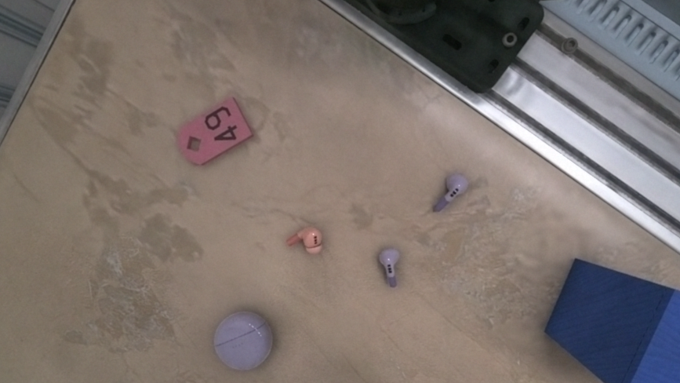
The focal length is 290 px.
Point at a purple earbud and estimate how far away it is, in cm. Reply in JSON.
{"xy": [455, 182], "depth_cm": 23.0}
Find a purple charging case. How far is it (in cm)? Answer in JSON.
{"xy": [238, 334], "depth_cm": 25.0}
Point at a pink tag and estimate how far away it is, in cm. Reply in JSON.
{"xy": [229, 133], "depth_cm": 25.1}
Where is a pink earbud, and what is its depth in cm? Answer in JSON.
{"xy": [311, 235], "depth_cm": 24.0}
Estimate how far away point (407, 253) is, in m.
0.251
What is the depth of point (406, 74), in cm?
23.8
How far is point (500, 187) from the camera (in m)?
0.239
